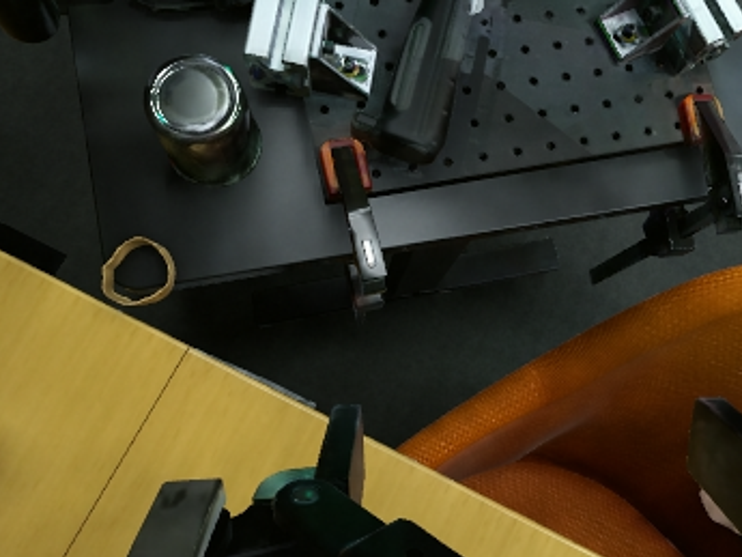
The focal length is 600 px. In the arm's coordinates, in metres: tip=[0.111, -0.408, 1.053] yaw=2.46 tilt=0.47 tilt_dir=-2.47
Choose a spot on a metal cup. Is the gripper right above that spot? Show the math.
Metal cup: pixel (213, 147)
Where the gripper would land: (372, 413)
Offset right in the picture ~ -0.127 m
Offset up in the picture ~ 0.155 m
Picture right, in the arm's axes = (cos(yaw), sin(yaw)) = (cos(2.46), sin(2.46)) = (-0.777, 0.630)
Picture up, in the arm's axes = (-sin(yaw), cos(yaw)) = (-0.630, -0.777)
Move = offset right * picture right + offset up * picture up = -0.127 * (-0.777, 0.630) + 0.155 * (-0.630, -0.777) = (0.001, -0.200) m
New position = tip + move = (0.111, -0.408) + (0.001, -0.200) = (0.112, -0.608) m
Distance to move = sqrt(0.001**2 + (-0.200)**2) = 0.200 m
Lined up (within 0.02 m)? 0.200 >= 0.02, so no
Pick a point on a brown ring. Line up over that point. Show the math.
Brown ring: pixel (125, 246)
Where the gripper would land: (372, 413)
Offset right in the picture ~ -0.188 m
Offset up in the picture ~ 0.106 m
Picture right, in the arm's axes = (cos(yaw), sin(yaw)) = (cos(2.46), sin(2.46)) = (-0.777, 0.630)
Picture up, in the arm's axes = (-sin(yaw), cos(yaw)) = (-0.630, -0.777)
Move = offset right * picture right + offset up * picture up = -0.188 * (-0.777, 0.630) + 0.106 * (-0.630, -0.777) = (0.079, -0.201) m
New position = tip + move = (0.111, -0.408) + (0.079, -0.201) = (0.190, -0.609) m
Distance to move = sqrt(0.079**2 + (-0.201)**2) = 0.216 m
Lined up to begin with (within 0.02 m)? 0.216 >= 0.02, so no
